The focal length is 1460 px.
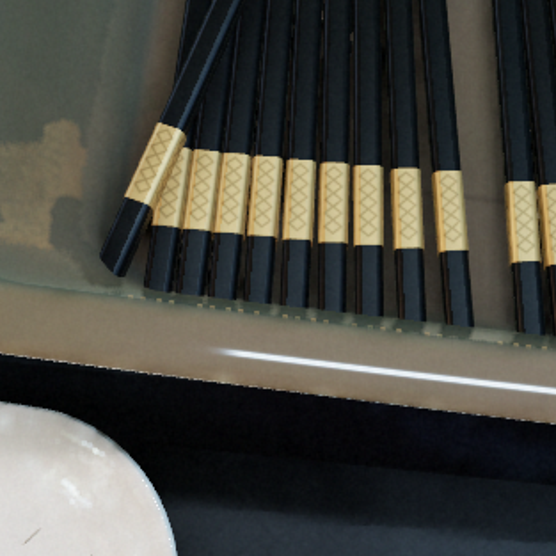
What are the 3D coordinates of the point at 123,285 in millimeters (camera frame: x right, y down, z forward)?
(-35, 2, 337)

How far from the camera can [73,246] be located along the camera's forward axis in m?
0.333

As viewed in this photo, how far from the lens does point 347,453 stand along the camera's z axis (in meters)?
0.343

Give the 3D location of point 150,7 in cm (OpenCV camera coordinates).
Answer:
(-3.2, -6.9, 37.2)

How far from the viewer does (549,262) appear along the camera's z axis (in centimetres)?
34.7

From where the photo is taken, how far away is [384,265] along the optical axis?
1.165 feet

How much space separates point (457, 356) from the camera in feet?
0.856

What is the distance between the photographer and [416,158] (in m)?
0.355

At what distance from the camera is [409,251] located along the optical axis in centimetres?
34.9

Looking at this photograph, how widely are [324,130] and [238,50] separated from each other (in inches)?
1.17

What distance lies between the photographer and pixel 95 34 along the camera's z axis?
344 millimetres

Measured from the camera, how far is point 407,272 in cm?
34.8

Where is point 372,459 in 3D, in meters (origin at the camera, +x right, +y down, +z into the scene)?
(0.022, 0.042, 0.343)
